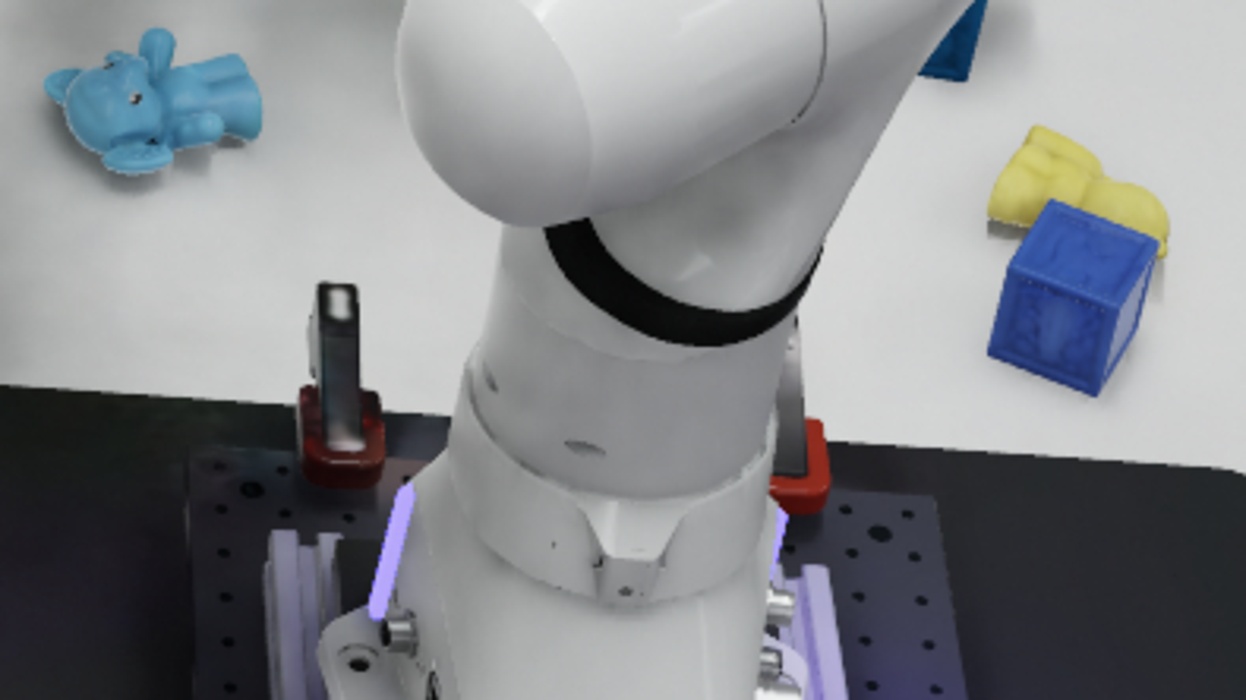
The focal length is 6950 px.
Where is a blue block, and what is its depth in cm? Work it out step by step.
Pixel: (1080, 329)
Edges: (1041, 378), (1103, 217)
Size in pixels = √((1103 − 1041)² + (378 − 217)²) = 173 px
True size ≈ 7.6 cm
Distance = focal length × true size ÷ size in pixels = 6950 × 7.6 ÷ 173 = 305.3 cm
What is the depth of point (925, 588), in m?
2.766
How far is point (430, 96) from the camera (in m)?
2.363
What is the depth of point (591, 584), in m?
2.524
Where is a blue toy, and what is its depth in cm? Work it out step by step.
Pixel: (146, 111)
Edges: (69, 125), (248, 71)
Size in pixels = √((248 − 69)² + (125 − 71)²) = 187 px
True size ≈ 8.7 cm
Distance = focal length × true size ÷ size in pixels = 6950 × 8.7 ÷ 187 = 323.3 cm
